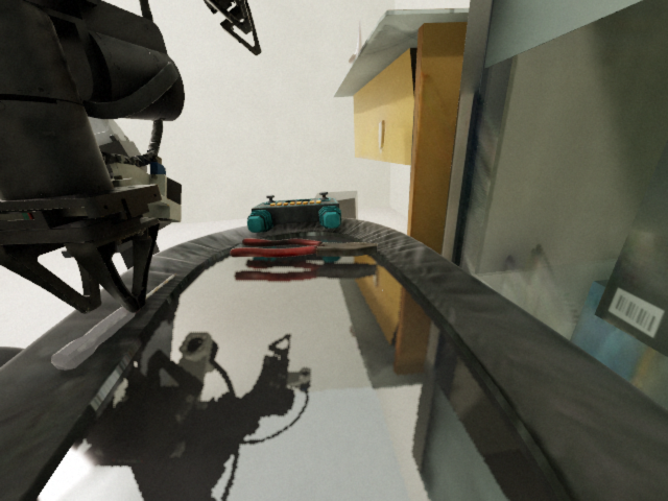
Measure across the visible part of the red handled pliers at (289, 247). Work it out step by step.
True size ≈ 18.7 cm
Endpoints: (237, 247), (376, 247)
Size in pixels = 376 - 237 = 139 px
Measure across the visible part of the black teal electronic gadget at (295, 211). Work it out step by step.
True size ≈ 15.6 cm
Endpoints: (249, 214), (340, 209)
Size in pixels = √((340 - 249)² + (214 - 209)²) = 91 px
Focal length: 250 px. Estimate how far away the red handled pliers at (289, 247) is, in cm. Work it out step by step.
Distance = focal length × true size / size in pixels = 250 × 18.7 / 139 = 33.6 cm
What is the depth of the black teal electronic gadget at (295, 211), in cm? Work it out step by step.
Distance = focal length × true size / size in pixels = 250 × 15.6 / 91 = 42.9 cm
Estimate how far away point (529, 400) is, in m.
0.14
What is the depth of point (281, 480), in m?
0.12
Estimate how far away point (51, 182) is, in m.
0.16
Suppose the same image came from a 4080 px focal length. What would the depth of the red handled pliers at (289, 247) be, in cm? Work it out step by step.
Distance = focal length × true size / size in pixels = 4080 × 18.7 / 139 = 548.9 cm
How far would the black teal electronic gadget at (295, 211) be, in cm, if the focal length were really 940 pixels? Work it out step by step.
Distance = focal length × true size / size in pixels = 940 × 15.6 / 91 = 161.1 cm
